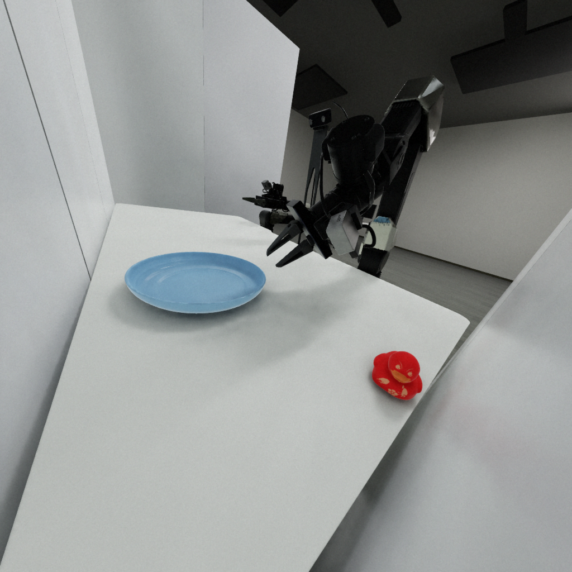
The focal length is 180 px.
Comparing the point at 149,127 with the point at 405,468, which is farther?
the point at 149,127

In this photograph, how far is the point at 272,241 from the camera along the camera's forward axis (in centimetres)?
70.8

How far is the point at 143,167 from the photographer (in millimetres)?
999

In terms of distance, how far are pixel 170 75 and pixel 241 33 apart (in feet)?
1.578

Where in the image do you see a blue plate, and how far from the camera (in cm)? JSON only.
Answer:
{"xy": [227, 273], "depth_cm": 35.5}

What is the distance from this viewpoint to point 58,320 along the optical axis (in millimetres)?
174

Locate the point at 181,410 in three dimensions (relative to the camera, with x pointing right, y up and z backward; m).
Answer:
(-0.078, -0.094, -0.135)

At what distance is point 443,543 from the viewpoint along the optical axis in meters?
0.057

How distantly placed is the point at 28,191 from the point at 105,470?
227 mm

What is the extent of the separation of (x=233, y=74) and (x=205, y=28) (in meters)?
0.182

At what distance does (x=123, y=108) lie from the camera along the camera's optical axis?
2.859 feet

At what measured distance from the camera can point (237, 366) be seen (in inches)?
7.00

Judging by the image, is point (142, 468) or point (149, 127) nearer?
point (142, 468)

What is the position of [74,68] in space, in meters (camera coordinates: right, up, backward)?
(-0.503, 0.518, -0.429)

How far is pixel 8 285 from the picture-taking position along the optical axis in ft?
0.395

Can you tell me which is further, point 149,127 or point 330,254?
point 149,127

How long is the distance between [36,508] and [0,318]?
0.106 meters

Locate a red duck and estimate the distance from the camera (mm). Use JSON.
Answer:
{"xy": [396, 369], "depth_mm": 169}

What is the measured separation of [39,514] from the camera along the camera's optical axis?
86 mm
